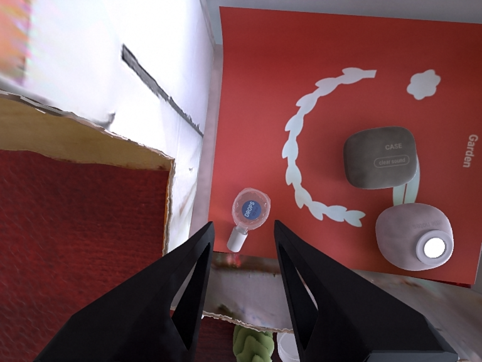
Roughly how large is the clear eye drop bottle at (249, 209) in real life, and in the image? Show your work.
True span ≈ 4.0 cm
Edge pixels: (239, 231), (259, 191)
Span in pixels = √((259 − 239)² + (231 − 191)²) = 45 px
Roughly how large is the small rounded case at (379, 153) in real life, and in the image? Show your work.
True span ≈ 4.9 cm
Edge pixels: (376, 127), (383, 188)
Span in pixels = √((383 − 376)² + (188 − 127)²) = 61 px
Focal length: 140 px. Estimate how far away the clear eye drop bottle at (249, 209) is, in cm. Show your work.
Depth = focal length × true span ÷ span in pixels = 140 × 4.0 ÷ 45 = 12.4 cm
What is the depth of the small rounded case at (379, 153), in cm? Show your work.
Depth = focal length × true span ÷ span in pixels = 140 × 4.9 ÷ 61 = 11.2 cm
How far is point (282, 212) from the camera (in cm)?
13.8
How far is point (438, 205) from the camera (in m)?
0.134
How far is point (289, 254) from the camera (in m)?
0.074
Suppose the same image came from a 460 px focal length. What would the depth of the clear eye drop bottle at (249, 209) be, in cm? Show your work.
Depth = focal length × true span ÷ span in pixels = 460 × 4.0 ÷ 45 = 40.9 cm
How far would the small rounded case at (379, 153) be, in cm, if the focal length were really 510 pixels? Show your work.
Depth = focal length × true span ÷ span in pixels = 510 × 4.9 ÷ 61 = 41.0 cm
